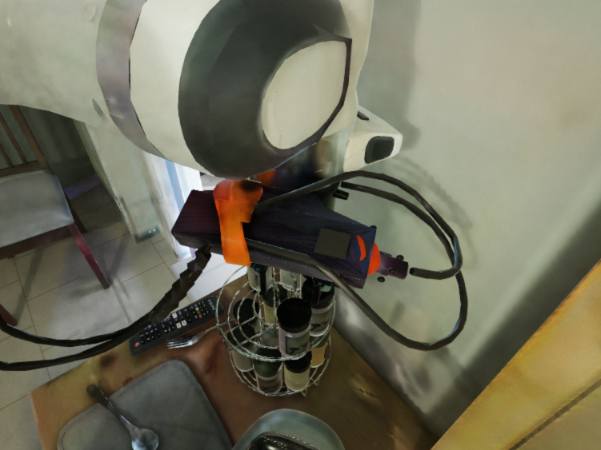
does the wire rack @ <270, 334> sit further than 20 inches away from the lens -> Yes
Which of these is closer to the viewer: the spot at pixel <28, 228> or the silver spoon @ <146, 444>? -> The silver spoon @ <146, 444>
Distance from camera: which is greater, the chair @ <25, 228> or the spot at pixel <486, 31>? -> The chair @ <25, 228>
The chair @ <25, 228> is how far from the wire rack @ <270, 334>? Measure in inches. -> 50.3 inches
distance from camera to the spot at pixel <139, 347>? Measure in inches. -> 25.6 inches
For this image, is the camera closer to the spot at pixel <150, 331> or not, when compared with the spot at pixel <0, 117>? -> Yes
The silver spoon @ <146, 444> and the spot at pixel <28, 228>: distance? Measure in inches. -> 49.8 inches
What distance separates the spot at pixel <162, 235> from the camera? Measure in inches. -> 82.0 inches
